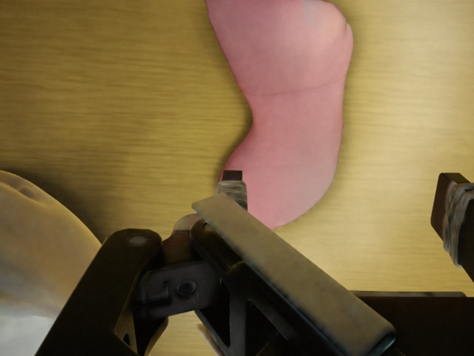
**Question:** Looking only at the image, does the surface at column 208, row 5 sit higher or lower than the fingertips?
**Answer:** higher

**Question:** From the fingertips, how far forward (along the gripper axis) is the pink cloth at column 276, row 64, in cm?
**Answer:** 8.8 centimeters

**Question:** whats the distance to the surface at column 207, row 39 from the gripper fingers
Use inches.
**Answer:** 5.5 inches

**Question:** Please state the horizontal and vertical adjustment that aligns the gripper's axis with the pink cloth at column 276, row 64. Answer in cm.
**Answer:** left 1.7 centimeters; up 3.1 centimeters

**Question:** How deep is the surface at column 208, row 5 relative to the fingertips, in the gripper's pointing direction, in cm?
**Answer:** 8.4 centimeters

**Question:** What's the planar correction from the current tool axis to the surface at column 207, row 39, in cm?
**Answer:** left 5.6 centimeters; up 4.1 centimeters

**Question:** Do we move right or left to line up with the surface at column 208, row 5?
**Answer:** left

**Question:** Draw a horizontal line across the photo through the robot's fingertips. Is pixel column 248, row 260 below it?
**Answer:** yes

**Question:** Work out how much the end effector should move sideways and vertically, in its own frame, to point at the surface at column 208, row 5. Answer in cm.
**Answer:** left 5.2 centimeters; up 6.1 centimeters

